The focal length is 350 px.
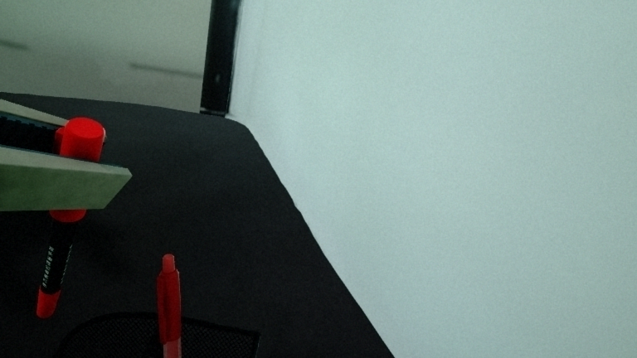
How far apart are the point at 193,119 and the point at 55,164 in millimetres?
732

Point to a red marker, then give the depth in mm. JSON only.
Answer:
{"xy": [58, 244], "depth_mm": 162}

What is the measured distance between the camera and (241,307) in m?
0.366

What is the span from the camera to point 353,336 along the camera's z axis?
0.366 metres

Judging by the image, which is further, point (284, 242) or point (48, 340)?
point (284, 242)

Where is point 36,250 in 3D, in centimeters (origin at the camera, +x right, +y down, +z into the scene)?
(-29.2, 7.4, 36.7)

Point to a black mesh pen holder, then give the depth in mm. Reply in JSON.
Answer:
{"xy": [155, 340], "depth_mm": 204}

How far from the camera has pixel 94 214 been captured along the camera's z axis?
0.440 metres

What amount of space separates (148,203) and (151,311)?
0.626ft

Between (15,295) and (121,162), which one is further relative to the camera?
(121,162)

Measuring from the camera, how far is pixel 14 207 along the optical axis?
11.6 centimetres

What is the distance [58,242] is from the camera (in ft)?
0.529

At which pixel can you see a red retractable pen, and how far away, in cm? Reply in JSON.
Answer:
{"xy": [172, 285], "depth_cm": 19.9}

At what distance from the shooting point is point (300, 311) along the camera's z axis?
1.246ft

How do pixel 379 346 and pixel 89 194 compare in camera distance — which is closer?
pixel 89 194

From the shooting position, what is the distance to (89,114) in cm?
69.7

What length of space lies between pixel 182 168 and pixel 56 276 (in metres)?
0.433

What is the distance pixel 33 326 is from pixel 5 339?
0.061ft

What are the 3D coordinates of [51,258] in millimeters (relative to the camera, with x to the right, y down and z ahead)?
(-127, 38, 168)

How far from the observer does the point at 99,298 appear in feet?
1.097
